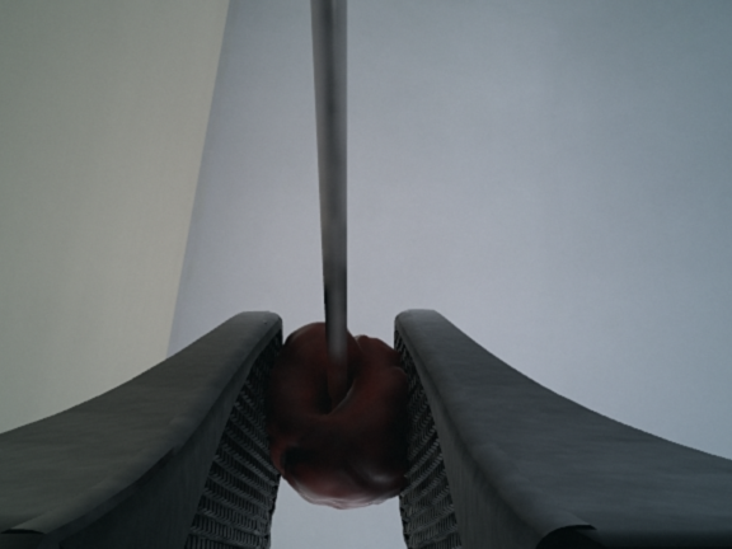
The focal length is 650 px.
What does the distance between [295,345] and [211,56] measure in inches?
16.29

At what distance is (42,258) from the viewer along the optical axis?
0.242 metres

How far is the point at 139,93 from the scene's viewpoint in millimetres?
328

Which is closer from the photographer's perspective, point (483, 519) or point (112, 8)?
point (483, 519)

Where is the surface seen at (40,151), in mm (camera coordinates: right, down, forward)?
(-121, -45, 238)

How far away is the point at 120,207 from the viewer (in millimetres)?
310

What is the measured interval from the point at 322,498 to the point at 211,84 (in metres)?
0.420

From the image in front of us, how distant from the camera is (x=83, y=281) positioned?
27.5 cm

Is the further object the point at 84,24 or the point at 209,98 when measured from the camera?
the point at 209,98

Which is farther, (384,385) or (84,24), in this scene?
(84,24)

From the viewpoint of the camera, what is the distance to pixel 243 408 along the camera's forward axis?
0.071 m

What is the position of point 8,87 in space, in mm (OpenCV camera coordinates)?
(-121, -63, 216)

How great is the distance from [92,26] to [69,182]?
0.232ft

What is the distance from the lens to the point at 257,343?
78 millimetres

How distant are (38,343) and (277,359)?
0.191m

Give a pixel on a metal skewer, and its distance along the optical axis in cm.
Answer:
(333, 130), 5.1 cm

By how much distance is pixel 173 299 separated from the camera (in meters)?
0.392

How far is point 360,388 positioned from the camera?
0.085 metres
